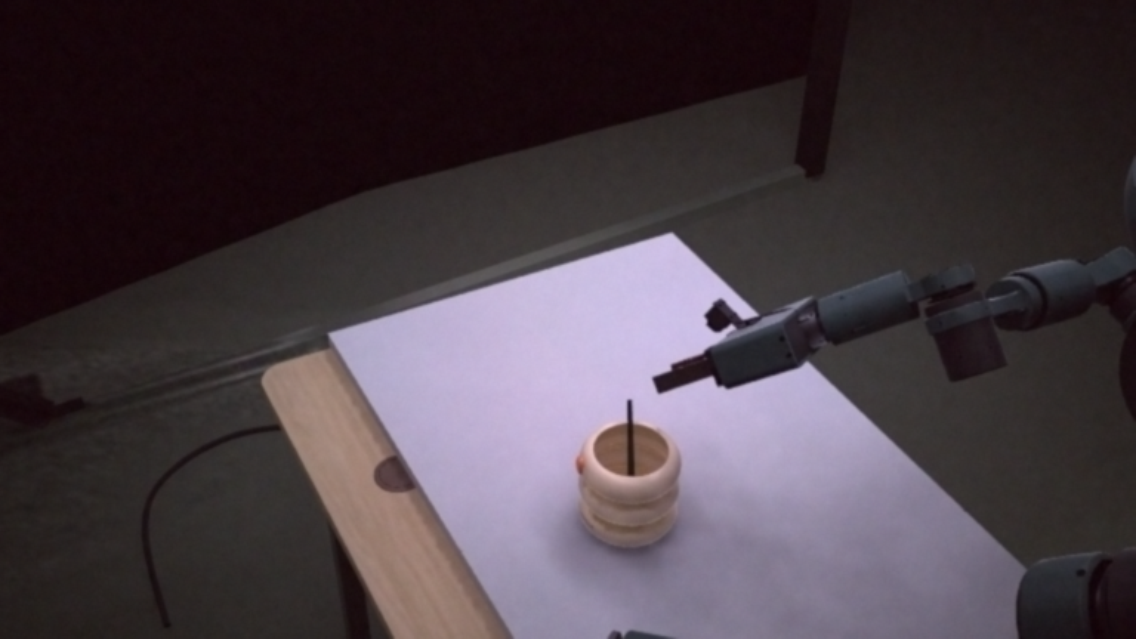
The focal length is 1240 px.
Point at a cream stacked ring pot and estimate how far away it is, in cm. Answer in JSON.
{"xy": [626, 499], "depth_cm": 123.2}
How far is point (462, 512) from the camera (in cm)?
132.1
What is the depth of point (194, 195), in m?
2.696
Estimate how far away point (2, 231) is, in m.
2.449
